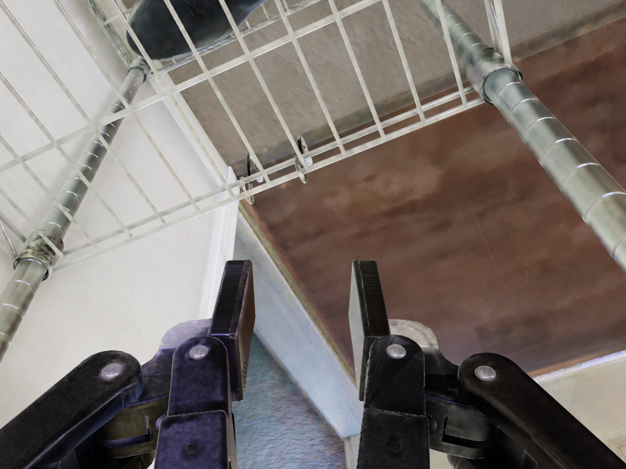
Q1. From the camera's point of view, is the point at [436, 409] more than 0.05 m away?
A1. yep

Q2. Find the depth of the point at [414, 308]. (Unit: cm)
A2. 133.2 cm

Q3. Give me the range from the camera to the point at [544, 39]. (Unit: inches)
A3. 36.5 in

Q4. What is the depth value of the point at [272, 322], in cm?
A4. 129.7 cm

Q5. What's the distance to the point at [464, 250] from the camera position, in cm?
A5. 122.4 cm

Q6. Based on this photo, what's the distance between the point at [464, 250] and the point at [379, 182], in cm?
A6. 28.5 cm

